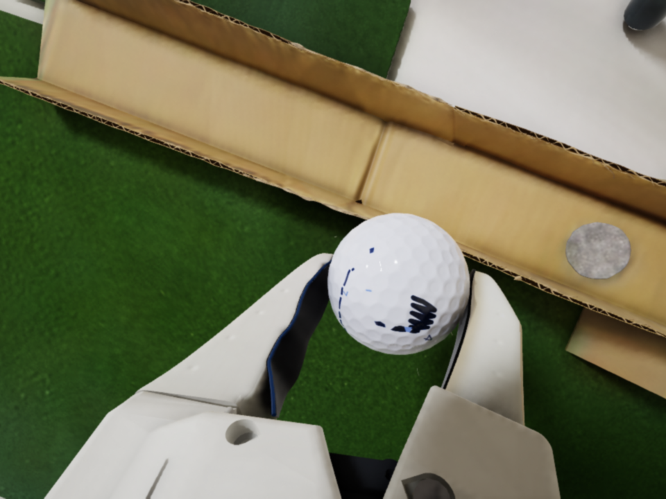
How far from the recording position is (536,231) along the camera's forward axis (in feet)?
0.55

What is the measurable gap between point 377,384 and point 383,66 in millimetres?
189

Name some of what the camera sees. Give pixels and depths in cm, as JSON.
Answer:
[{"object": "brown cardboard channel", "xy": [266, 96], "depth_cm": 19.5}, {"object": "white golf ball", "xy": [379, 300], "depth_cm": 8.4}]

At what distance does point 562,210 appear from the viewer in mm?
164

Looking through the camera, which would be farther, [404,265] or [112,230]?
[112,230]

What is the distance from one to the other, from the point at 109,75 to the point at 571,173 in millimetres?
256

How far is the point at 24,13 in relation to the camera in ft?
0.70

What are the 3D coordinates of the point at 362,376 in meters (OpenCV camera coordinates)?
(0.019, 0.080, 0.209)

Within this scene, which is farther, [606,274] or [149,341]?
[149,341]

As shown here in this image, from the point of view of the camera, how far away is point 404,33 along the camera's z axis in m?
0.19

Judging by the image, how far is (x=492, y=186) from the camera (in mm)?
173

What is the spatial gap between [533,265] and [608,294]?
0.121 ft

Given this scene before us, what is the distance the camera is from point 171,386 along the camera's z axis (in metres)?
0.06

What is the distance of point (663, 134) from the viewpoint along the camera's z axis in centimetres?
18.1

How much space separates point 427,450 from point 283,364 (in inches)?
1.62

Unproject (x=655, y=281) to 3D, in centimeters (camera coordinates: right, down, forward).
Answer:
(15.7, 1.6, 15.2)

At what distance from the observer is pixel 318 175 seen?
0.20 metres

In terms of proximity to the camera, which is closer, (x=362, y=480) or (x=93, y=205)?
(x=362, y=480)
